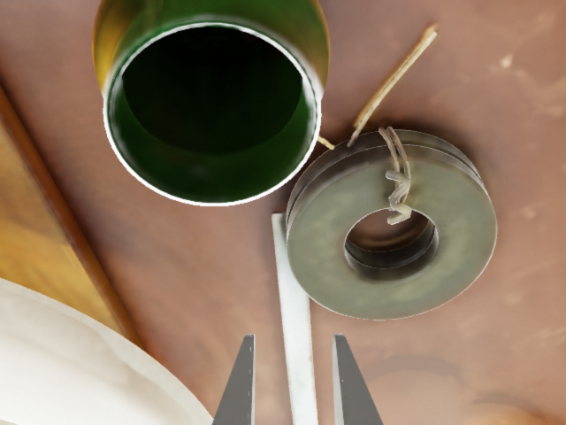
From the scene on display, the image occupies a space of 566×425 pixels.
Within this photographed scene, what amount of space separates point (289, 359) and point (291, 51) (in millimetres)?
189

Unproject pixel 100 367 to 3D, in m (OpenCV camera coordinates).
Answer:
(-0.048, 0.041, 0.177)

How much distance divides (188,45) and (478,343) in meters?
0.171

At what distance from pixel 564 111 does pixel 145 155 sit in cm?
14.4

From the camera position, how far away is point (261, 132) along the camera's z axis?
0.151 metres

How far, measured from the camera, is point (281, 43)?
0.107 metres

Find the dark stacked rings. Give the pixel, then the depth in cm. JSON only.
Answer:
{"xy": [330, 196], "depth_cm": 20.5}

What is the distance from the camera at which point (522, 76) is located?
0.203 meters

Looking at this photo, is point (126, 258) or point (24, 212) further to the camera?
point (126, 258)

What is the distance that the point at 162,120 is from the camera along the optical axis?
152 millimetres

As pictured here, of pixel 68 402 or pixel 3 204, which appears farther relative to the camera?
pixel 3 204

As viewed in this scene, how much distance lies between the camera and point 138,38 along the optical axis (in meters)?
0.105

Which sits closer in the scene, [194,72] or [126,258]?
[194,72]

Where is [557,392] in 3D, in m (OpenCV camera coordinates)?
(0.121, 0.080, 0.299)

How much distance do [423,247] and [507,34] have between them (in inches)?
2.98

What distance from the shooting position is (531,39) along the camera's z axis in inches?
7.69

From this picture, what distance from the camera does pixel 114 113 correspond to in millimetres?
114

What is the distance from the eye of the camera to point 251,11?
0.357 ft
